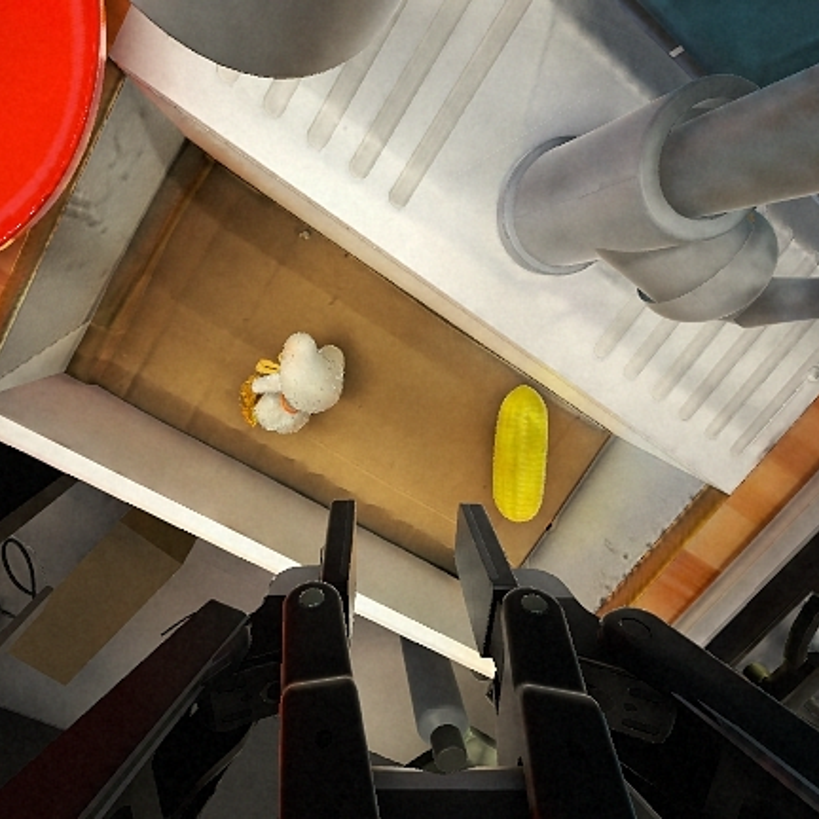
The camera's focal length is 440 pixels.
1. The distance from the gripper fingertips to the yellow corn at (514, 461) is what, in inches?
About 6.2 inches from the yellow corn at (514, 461).
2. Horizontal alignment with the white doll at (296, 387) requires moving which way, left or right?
Pretty sure it's left.
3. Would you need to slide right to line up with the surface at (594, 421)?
yep
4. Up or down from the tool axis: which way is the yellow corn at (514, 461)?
Go down.
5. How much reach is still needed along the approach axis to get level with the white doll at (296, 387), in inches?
About 4.2 inches, forward only.
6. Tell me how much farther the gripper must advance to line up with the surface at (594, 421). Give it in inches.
Approx. 6.4 inches.
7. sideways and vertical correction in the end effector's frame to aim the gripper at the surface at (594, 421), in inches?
It's 5.7 inches right and 1.2 inches down.
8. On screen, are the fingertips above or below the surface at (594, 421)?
In the picture, the fingertips are below the surface at (594, 421).
